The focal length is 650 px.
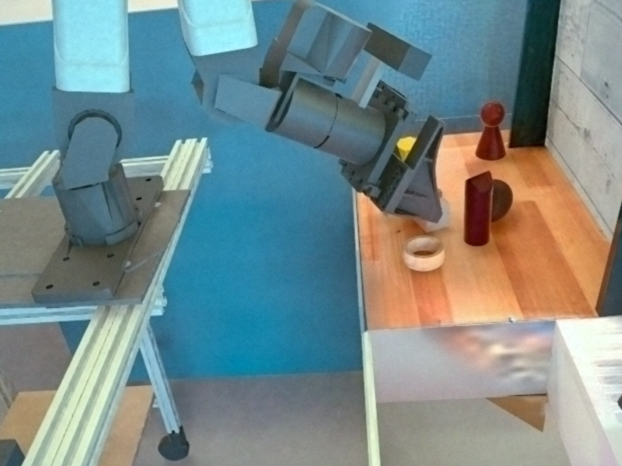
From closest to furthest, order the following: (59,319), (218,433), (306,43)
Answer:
(306,43)
(59,319)
(218,433)

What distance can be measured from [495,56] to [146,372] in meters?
0.887

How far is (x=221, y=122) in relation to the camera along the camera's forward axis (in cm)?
55.4

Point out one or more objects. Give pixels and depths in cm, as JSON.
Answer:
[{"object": "pale ring", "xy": [439, 250], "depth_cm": 63.7}, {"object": "dark red pointed cylinder", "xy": [479, 201], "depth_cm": 63.5}]

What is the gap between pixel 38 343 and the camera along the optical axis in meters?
1.450

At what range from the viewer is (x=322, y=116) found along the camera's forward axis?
23.02 inches

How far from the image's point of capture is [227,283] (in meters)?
1.172

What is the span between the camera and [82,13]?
0.489m

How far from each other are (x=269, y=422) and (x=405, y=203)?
0.686m

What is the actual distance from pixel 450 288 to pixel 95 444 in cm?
34.1

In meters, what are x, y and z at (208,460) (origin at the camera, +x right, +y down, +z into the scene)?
(-0.180, 0.400, 1.133)

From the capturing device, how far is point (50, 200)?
0.698 metres

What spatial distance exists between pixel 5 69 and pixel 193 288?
0.475 metres

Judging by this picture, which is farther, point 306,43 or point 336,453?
point 336,453

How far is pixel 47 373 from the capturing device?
1.364m

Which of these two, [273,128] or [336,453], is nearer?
[273,128]

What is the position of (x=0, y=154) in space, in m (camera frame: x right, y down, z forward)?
(-0.488, -0.123, 1.014)

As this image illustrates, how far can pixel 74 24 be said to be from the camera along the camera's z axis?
1.610 feet
